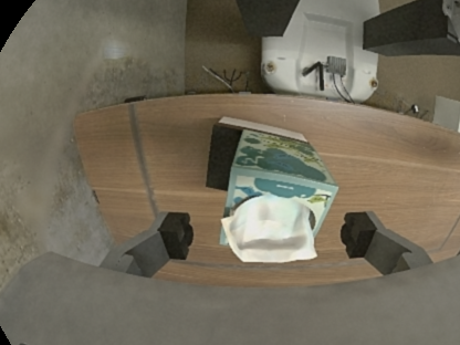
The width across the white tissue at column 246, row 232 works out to 9 cm.
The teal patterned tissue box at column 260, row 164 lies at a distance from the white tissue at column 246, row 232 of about 7 cm.
